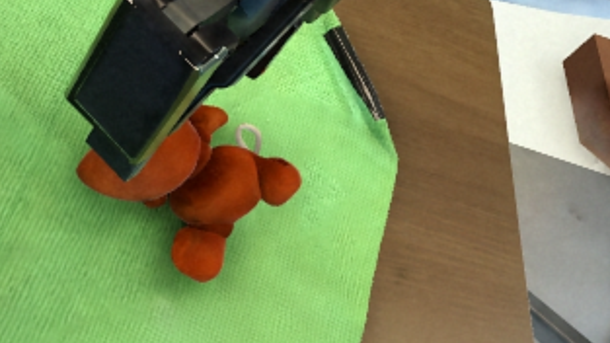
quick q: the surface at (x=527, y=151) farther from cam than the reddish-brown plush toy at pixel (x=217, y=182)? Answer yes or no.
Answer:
Yes.
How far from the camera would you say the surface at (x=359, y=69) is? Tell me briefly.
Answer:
Looks like 52.5 centimetres.
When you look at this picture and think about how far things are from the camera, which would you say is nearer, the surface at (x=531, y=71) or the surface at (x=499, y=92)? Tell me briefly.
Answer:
It's the surface at (x=499, y=92).
